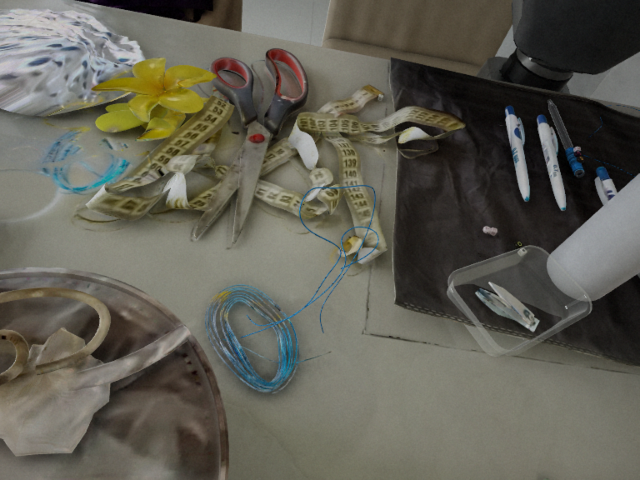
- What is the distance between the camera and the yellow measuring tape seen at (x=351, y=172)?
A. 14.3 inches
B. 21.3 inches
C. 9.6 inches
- A. 14.3 inches
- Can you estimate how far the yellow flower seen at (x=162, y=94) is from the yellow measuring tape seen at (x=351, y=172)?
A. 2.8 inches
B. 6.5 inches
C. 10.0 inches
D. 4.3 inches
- B. 6.5 inches
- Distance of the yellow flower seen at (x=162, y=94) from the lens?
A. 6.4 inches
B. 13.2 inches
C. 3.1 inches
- B. 13.2 inches
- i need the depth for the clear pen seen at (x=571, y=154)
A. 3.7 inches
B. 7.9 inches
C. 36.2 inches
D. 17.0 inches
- D. 17.0 inches
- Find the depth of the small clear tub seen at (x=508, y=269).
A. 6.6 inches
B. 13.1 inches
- B. 13.1 inches
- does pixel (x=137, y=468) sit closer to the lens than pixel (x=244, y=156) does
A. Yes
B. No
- A. Yes
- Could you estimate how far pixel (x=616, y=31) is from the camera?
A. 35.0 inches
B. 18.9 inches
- B. 18.9 inches
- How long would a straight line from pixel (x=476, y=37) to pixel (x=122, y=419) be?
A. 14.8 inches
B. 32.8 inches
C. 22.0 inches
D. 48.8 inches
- D. 48.8 inches
